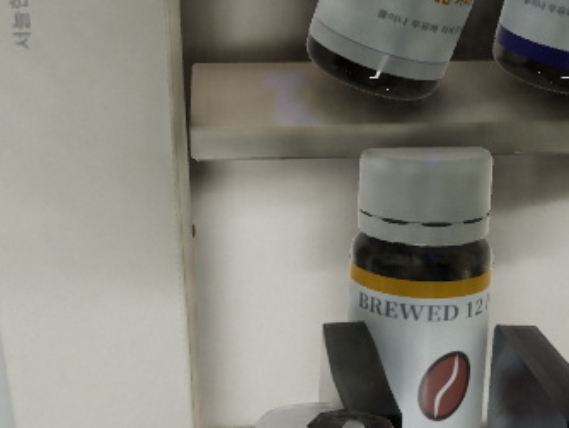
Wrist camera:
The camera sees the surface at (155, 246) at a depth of 167 millimeters.
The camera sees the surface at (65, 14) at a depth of 149 millimeters.
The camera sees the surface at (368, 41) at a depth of 156 millimeters.
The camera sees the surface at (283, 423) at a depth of 134 millimeters.
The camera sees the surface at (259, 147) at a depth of 163 millimeters.
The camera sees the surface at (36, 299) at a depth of 173 millimeters.
